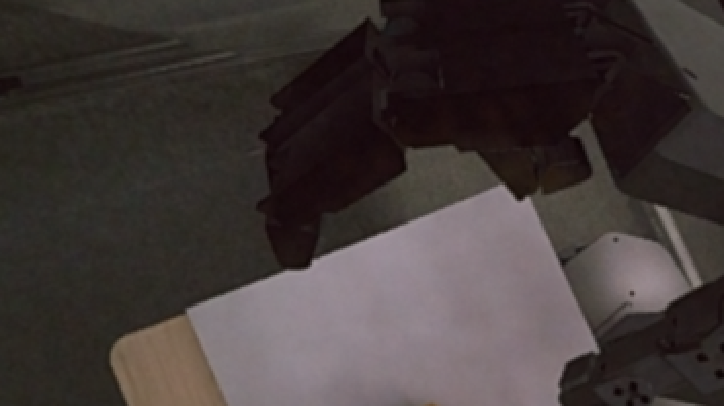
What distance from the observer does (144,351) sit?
0.572 metres

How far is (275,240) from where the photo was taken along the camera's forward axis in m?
0.157

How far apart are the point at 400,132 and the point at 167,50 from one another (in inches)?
61.17

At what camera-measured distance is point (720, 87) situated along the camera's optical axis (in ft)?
0.367

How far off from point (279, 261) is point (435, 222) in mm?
470

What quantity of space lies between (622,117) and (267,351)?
0.527m

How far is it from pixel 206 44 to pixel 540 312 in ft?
4.383

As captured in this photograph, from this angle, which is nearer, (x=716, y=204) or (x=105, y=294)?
(x=716, y=204)

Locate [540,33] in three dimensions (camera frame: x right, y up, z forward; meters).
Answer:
(0.052, 0.047, 0.119)

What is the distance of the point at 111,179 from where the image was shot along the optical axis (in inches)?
54.73

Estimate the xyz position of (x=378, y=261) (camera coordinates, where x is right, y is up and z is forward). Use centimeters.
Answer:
(3.2, -8.4, 59.4)

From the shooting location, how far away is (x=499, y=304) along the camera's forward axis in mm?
585

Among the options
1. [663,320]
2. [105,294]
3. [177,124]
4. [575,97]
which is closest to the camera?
[575,97]

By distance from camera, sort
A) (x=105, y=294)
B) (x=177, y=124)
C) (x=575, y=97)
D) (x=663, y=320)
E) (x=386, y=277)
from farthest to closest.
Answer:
1. (x=177, y=124)
2. (x=105, y=294)
3. (x=386, y=277)
4. (x=663, y=320)
5. (x=575, y=97)

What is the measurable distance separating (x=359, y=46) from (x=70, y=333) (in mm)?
1397

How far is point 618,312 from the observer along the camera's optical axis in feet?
2.989

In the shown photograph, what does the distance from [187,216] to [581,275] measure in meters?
1.103

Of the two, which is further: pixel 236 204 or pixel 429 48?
pixel 236 204

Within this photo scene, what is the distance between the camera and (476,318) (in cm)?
57.8

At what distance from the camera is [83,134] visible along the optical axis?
4.666ft

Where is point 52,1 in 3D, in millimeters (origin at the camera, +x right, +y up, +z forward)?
(-830, 550, 1529)

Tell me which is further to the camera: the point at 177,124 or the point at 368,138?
the point at 177,124

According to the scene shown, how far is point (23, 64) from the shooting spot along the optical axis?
146.9cm
